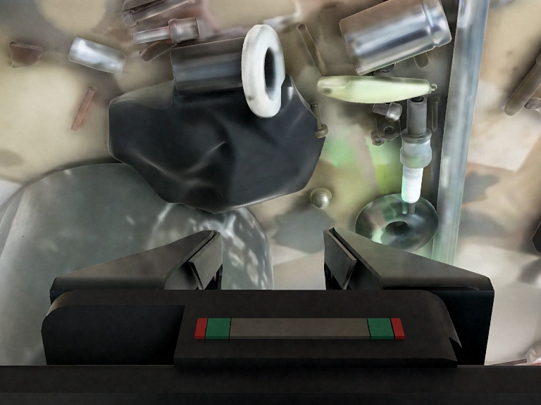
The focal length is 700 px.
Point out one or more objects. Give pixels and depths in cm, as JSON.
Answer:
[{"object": "long metal bar", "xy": [476, 20], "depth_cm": 29.3}, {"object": "dark grey cylinder", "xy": [221, 72], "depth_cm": 29.9}, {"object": "silver socket", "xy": [423, 24], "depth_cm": 28.1}, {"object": "short silver-white cylinder", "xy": [90, 59], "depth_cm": 30.7}, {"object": "black cloth", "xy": [182, 164], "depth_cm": 30.7}, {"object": "spark plug", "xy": [411, 188], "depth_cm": 35.9}]

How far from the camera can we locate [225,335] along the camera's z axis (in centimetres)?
11.0

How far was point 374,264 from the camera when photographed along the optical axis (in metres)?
0.14

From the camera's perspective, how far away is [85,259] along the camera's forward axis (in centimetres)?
31.4

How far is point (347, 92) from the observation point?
12.58 inches

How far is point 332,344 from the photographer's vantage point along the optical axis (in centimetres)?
10.9

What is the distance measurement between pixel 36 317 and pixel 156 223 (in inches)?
2.77

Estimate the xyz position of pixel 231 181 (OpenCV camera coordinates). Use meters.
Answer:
(-0.018, -0.010, 0.323)

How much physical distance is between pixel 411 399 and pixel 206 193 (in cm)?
24.4

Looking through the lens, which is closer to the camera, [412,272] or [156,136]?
[412,272]

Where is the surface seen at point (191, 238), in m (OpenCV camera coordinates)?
(-0.020, 0.009, 0.180)

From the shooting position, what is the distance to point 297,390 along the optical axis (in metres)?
0.10

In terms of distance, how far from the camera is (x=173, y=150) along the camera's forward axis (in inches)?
12.08

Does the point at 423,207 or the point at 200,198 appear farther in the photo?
the point at 423,207

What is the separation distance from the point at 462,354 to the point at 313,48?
0.22m

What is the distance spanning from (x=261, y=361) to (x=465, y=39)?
232mm

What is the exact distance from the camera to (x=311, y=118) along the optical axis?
0.34 metres

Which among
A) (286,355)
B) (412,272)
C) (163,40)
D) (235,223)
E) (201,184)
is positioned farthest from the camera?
(235,223)
